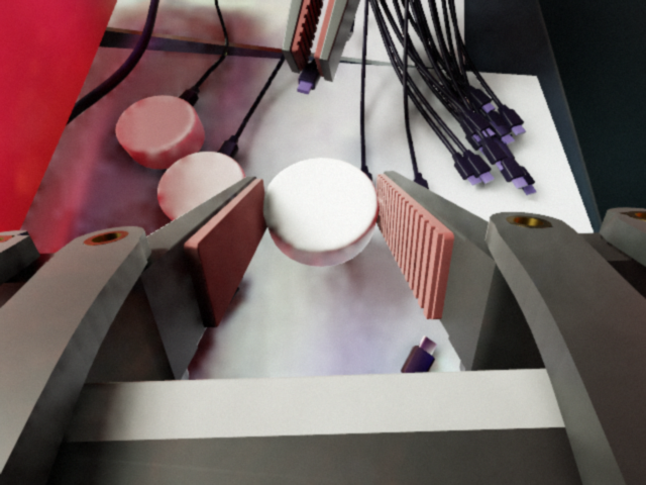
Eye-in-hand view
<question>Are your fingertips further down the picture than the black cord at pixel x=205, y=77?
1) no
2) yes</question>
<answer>2)</answer>
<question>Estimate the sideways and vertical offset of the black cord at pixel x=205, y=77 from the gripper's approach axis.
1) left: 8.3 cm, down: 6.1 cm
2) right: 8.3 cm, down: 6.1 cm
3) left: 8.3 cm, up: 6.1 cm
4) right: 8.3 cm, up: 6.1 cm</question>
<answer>3)</answer>
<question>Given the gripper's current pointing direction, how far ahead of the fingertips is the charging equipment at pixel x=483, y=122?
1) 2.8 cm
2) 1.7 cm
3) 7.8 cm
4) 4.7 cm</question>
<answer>3)</answer>
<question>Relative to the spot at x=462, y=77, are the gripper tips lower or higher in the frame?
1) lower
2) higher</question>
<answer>1)</answer>
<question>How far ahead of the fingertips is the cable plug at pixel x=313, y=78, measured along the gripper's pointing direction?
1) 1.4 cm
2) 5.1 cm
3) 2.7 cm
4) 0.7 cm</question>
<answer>2)</answer>
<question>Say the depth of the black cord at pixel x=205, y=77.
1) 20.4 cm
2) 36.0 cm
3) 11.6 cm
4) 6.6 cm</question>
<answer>1)</answer>
